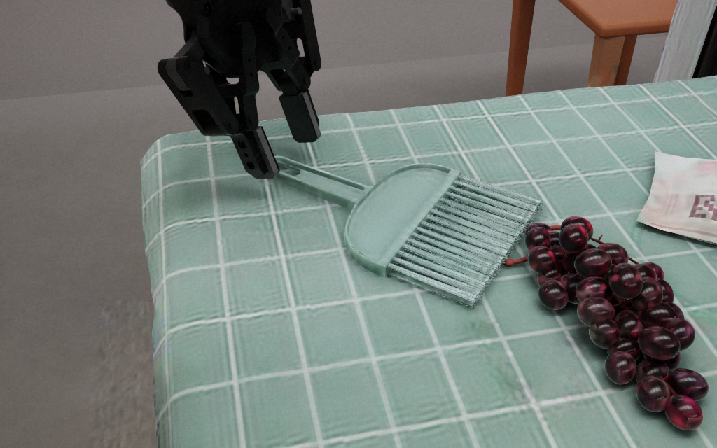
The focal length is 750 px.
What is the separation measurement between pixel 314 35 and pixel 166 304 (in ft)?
0.725

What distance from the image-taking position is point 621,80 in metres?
1.915

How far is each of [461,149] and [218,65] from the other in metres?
0.204

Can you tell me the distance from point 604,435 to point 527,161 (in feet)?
0.811

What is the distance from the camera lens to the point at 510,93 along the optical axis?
1789 mm

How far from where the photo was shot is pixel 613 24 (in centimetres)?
131.8

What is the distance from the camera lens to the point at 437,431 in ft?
1.250

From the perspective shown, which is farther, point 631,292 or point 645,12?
point 645,12

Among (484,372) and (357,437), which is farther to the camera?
(484,372)

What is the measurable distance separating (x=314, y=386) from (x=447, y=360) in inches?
3.01

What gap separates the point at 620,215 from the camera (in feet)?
1.716

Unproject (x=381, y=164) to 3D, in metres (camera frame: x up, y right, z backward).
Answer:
(0.045, 0.018, -0.565)

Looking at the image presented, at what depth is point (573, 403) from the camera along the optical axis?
0.396 m

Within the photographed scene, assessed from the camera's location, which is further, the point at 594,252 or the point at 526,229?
the point at 526,229

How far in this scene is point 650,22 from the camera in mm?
1330

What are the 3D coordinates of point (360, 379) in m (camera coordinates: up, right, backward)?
(-0.084, 0.001, -0.406)

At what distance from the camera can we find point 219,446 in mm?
371

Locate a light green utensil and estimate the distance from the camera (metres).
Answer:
(373, 227), 0.499 metres
